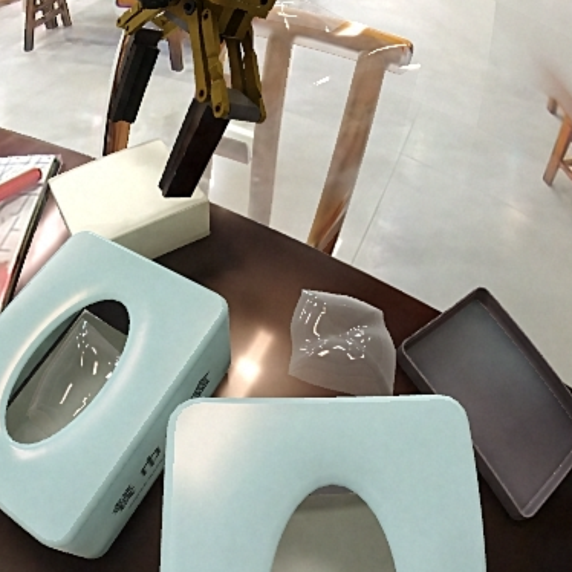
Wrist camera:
In camera coordinates, the clear plastic wrapper @ (332, 352) has a depth of 0.299 meters.
From where the picture was taken, the dark grey tray @ (467, 352) is about 0.325 meters away.
From where the picture was taken, the spot at (208, 39) is about 0.225 meters away.
The camera depth at the spot at (94, 240) is 0.244 meters.
